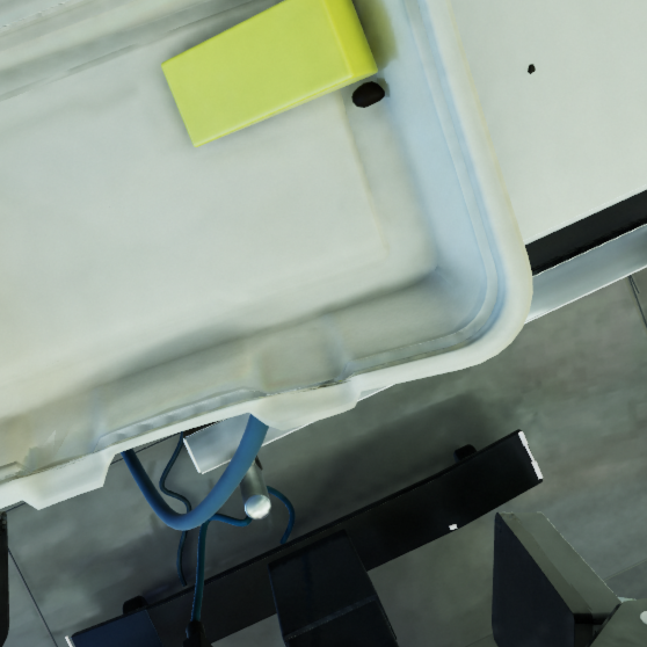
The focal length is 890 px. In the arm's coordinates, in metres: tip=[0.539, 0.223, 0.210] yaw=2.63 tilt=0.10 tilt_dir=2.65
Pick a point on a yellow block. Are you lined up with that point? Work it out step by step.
Yellow block: at (305, 40)
Where the gripper would land: (219, 384)
Gap right in the image ≈ 0.024 m
Gap up in the image ≈ 0.105 m
Image right, in the arm's axes = (cos(yaw), sin(yaw)) = (cos(2.63), sin(2.63)) = (-0.872, 0.490)
Image up, in the arm's axes = (-sin(yaw), cos(yaw)) = (-0.490, -0.872)
Move = gap right × image right + gap up × image up = 0.024 × (-0.872, 0.490) + 0.105 × (-0.490, -0.872) = (-0.072, -0.080) m
Target = tip + move = (0.539, 0.223) + (-0.072, -0.080) = (0.467, 0.143) m
Distance to move = √((-0.072)² + (-0.080)²) = 0.108 m
Lined up (within 0.02 m)? 0.108 ≥ 0.02, so no
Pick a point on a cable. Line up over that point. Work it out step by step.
Cable: at (247, 457)
Where the gripper would land: (219, 384)
Gap right in the image ≈ 0.013 m
Gap up in the image ≈ -0.042 m
Image right, in the arm's axes = (cos(yaw), sin(yaw)) = (cos(2.63), sin(2.63)) = (-0.872, 0.490)
Image up, in the arm's axes = (-sin(yaw), cos(yaw)) = (-0.490, -0.872)
Move = gap right × image right + gap up × image up = 0.013 × (-0.872, 0.490) + (-0.042) × (-0.490, -0.872) = (0.009, 0.043) m
Target = tip + move = (0.539, 0.223) + (0.009, 0.043) = (0.548, 0.266) m
Distance to move = √(0.009² + 0.043²) = 0.044 m
Lined up before the move (within 0.02 m)? 0.044 ≥ 0.02, so no
